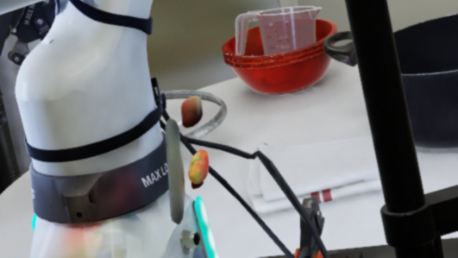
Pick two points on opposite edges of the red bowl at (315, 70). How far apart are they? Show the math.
True span ≈ 12.3 cm
Opposite edges: (239, 77), (328, 68)
Span in pixels = √((328 − 239)² + (77 − 68)²) = 89 px
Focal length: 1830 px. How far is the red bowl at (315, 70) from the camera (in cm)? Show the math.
Depth = focal length × true span / span in pixels = 1830 × 12.3 / 89 = 252.9 cm
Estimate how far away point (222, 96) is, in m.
2.584
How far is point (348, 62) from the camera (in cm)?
229.0
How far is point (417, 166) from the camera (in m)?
1.260
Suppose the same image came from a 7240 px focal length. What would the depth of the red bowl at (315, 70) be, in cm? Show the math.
Depth = focal length × true span / span in pixels = 7240 × 12.3 / 89 = 1000.6 cm
